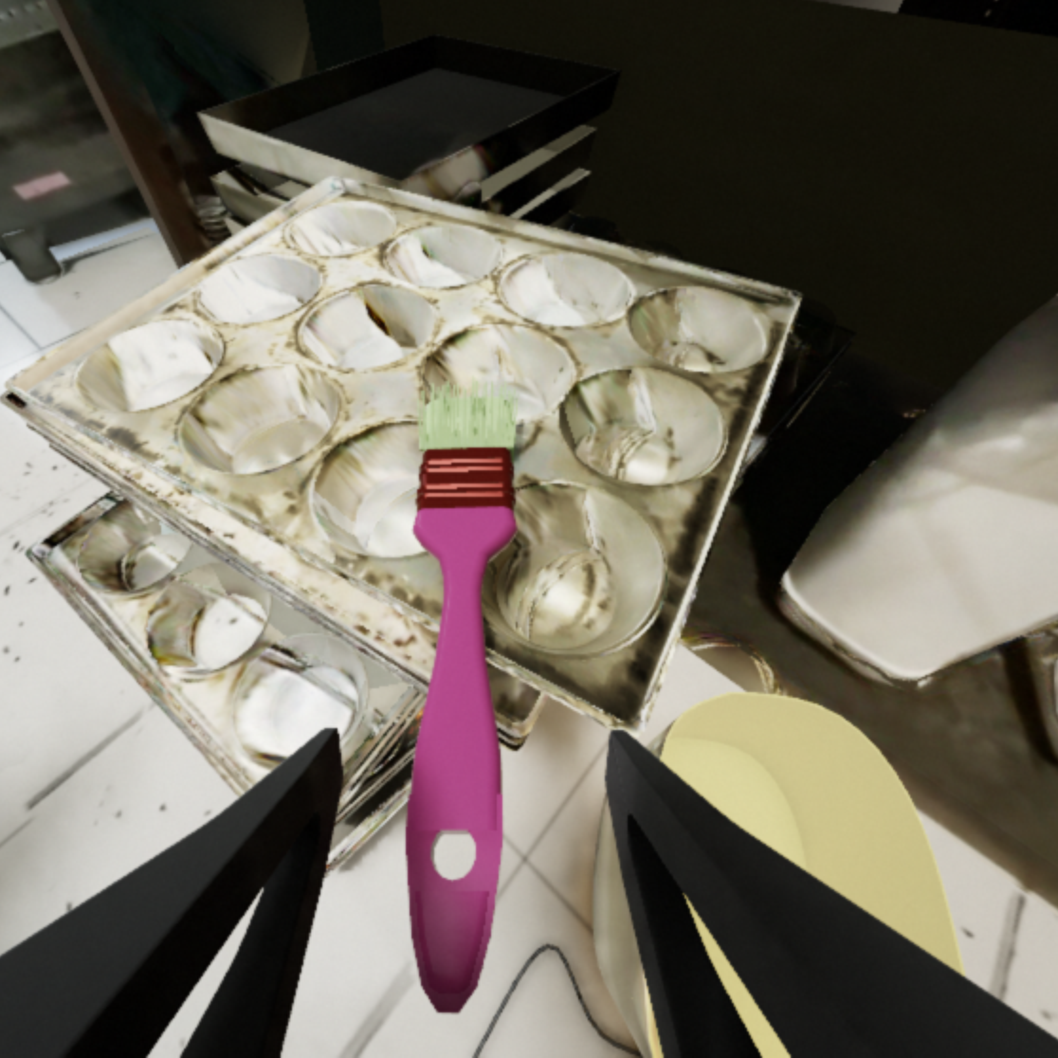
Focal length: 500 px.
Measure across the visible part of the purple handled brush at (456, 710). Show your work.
Actual size ≈ 19.7 cm
Edge pixels: (443, 1012), (470, 394)
Size in the image = √((470 - 443)² + (1012 - 394)²) = 619 px
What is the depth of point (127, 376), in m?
0.288
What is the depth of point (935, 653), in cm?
31.9
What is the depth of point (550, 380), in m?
0.269
